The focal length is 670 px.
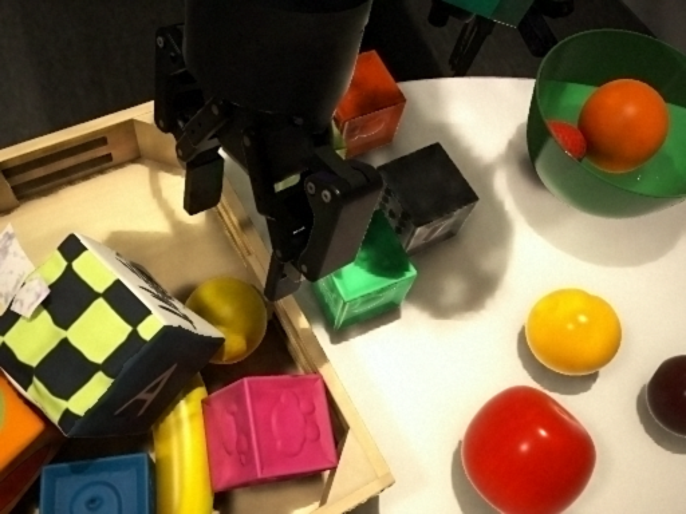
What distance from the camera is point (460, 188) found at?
477 mm

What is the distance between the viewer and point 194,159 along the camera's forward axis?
0.364 metres

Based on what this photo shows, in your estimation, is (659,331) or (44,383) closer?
(44,383)

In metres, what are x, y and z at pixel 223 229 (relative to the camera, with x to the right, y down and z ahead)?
(-0.087, -0.020, 0.488)

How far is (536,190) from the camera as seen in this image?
1.805 feet

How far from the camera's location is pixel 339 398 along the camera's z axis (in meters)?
0.398

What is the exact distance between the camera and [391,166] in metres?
0.475

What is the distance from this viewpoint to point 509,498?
386 millimetres

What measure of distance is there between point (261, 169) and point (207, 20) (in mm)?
72

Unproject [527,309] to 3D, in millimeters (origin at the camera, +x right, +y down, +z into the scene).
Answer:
(137, 39, 501)

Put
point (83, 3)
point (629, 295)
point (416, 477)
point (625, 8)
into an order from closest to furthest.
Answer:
point (416, 477), point (629, 295), point (83, 3), point (625, 8)

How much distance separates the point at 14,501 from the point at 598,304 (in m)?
0.374

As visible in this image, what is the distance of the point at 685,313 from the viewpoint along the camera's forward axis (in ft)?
1.703

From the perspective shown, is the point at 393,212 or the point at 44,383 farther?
the point at 393,212

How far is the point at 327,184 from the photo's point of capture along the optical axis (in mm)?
278

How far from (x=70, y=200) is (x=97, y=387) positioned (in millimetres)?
203

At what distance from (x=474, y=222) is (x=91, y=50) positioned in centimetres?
121.1
